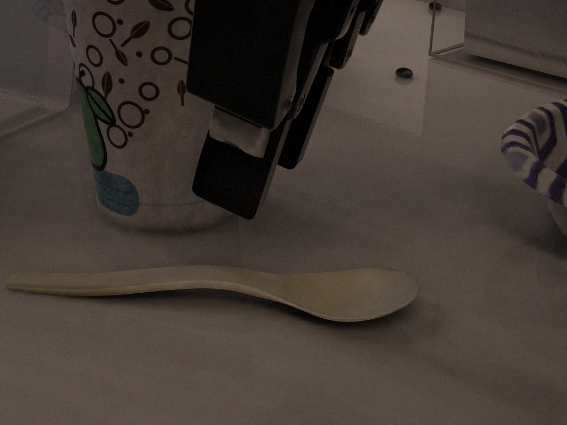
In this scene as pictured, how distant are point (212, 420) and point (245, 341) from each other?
0.150 feet

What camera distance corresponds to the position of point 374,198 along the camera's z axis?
47.7 cm

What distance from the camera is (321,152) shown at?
52.5 cm

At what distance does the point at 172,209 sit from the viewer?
17.07 inches

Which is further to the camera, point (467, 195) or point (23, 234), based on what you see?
point (467, 195)

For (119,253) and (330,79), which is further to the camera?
(119,253)

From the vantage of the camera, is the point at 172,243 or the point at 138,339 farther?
the point at 172,243

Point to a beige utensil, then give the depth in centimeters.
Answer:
(325, 293), 39.3 centimeters

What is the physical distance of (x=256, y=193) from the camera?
33.3cm

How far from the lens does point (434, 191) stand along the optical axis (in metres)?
0.49

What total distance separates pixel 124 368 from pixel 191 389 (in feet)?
0.08

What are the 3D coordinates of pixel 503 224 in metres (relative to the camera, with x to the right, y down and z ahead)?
(0.091, 0.005, 0.457)

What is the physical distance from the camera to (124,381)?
343 mm

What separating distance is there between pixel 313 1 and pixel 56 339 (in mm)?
156

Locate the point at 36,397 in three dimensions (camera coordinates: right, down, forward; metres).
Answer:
(-0.075, 0.056, 0.333)

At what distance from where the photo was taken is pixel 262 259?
16.58 inches

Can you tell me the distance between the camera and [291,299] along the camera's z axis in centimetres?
38.1

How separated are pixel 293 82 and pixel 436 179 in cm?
22.1
